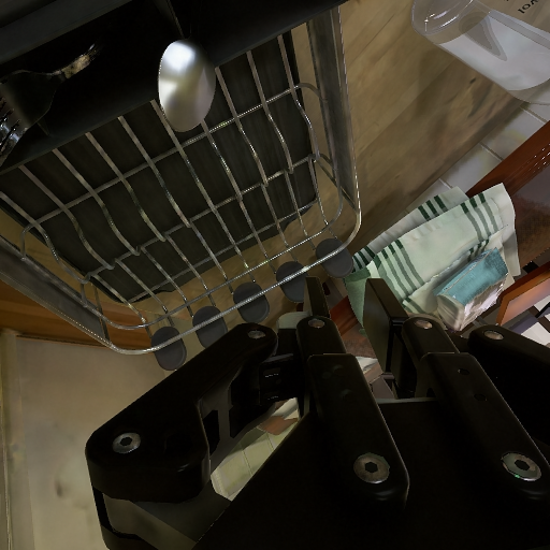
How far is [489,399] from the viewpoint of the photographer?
0.09 m

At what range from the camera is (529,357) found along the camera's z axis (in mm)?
109

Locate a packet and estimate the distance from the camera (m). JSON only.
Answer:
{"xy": [453, 297], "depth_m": 0.547}

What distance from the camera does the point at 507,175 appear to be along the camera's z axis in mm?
511

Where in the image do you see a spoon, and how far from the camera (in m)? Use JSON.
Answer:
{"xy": [184, 98], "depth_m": 0.231}

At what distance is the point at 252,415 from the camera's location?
121 millimetres

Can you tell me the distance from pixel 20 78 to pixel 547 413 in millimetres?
270

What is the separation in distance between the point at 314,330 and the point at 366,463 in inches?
2.06

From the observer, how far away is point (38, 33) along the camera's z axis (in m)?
0.20

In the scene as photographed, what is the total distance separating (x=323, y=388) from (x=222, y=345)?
0.110 ft

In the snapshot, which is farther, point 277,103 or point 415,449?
point 277,103

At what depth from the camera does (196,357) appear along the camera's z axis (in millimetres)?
107

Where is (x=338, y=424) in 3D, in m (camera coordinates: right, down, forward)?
(0.012, 0.029, 0.080)

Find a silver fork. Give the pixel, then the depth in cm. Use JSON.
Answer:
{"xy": [26, 105], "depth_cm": 22.7}

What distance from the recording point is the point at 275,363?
0.12m

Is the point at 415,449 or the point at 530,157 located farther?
the point at 530,157

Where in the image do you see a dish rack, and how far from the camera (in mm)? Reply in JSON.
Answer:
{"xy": [288, 274], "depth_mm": 533}

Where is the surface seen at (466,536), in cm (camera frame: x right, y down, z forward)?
(3.0, 4.1, 6.6)

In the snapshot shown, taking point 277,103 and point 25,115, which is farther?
point 277,103

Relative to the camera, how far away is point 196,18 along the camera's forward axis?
24.7 centimetres

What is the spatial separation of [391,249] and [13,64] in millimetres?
436
